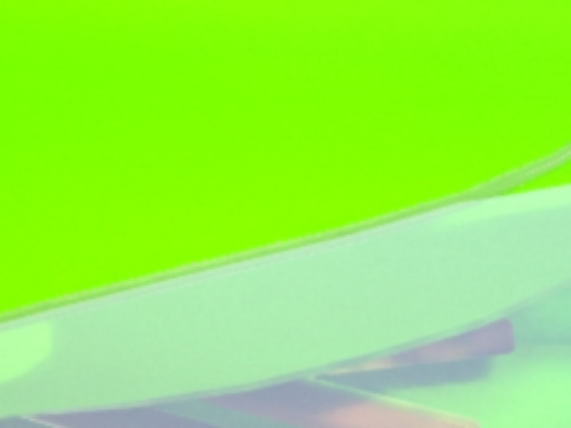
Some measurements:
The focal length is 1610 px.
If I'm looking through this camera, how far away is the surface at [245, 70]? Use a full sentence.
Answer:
The surface at [245, 70] lies at roughly 9.1 inches from the camera.
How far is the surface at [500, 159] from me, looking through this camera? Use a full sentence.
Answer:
The distance between the lens and the surface at [500, 159] is 8.6 inches.
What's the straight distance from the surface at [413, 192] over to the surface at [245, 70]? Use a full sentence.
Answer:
The real-world distance between the surface at [413, 192] and the surface at [245, 70] is approximately 1.3 inches.
